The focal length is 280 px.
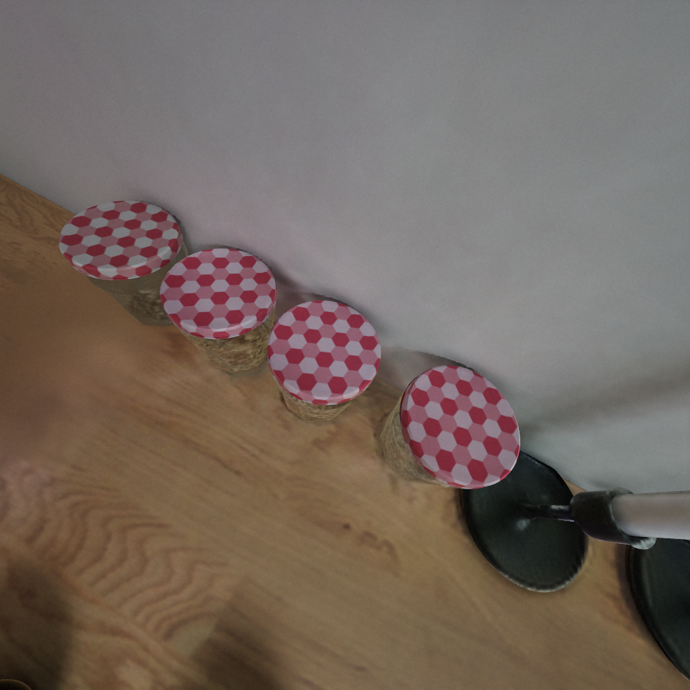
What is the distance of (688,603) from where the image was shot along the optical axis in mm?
240

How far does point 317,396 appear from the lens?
18.9 centimetres

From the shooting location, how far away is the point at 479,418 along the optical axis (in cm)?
20.0

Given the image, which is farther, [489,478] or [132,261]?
[132,261]

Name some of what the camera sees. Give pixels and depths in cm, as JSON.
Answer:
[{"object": "white candle", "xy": [671, 523], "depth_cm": 15.0}]

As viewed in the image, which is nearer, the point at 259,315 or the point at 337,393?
the point at 337,393

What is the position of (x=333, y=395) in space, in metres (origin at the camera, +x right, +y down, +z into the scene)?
(-0.008, 0.034, 0.191)

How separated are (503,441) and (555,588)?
0.503 feet

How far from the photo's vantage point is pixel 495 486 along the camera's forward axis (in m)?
0.263

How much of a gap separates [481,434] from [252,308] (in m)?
0.191

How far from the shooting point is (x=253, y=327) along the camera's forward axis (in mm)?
218

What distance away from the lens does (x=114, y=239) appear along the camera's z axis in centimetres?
22.9

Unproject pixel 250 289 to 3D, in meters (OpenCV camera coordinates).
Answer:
(-0.076, -0.045, 0.225)

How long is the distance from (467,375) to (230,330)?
18.3cm

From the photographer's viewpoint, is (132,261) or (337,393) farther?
(132,261)

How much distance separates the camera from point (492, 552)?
0.778ft

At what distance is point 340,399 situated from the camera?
7.63 inches

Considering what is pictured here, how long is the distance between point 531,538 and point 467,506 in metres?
0.059
